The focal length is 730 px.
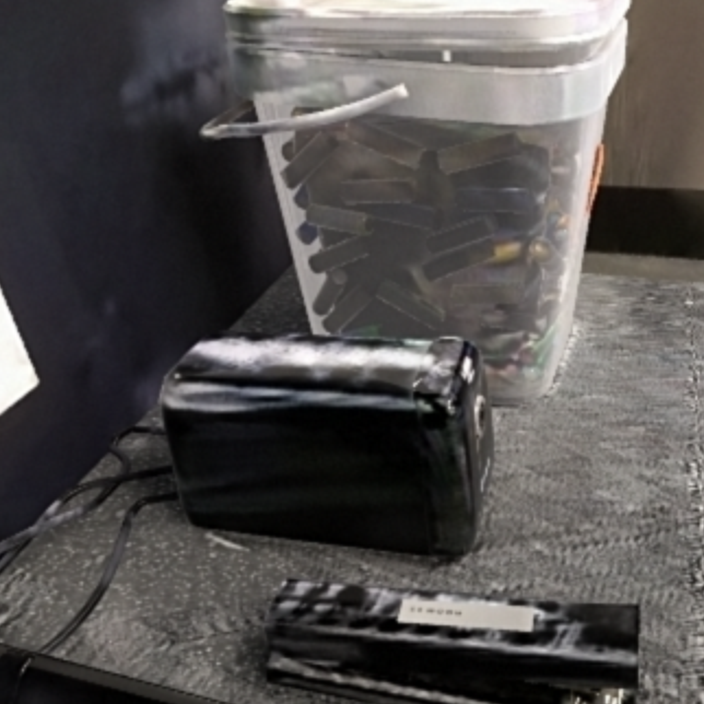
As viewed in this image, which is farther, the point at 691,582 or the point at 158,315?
the point at 158,315

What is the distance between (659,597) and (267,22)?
0.366 metres

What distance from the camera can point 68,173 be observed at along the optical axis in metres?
0.454

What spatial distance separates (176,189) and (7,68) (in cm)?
15.0

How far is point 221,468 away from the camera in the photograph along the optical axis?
15.81 inches

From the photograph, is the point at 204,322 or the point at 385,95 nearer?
the point at 385,95

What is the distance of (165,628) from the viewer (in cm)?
37.5

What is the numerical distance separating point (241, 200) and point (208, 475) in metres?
0.297

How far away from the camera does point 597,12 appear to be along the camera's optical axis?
14.11 inches

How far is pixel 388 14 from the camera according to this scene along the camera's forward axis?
384 millimetres

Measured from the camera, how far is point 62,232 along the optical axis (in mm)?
453

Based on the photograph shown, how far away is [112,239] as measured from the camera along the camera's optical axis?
0.493 metres

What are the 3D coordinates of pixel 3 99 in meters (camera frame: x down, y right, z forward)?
(-0.125, -0.171, 0.409)

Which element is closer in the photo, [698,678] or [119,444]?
[698,678]

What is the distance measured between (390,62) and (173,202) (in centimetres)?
21.7

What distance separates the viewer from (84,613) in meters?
0.385

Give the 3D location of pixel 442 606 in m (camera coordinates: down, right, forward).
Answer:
(0.109, 0.040, 0.303)
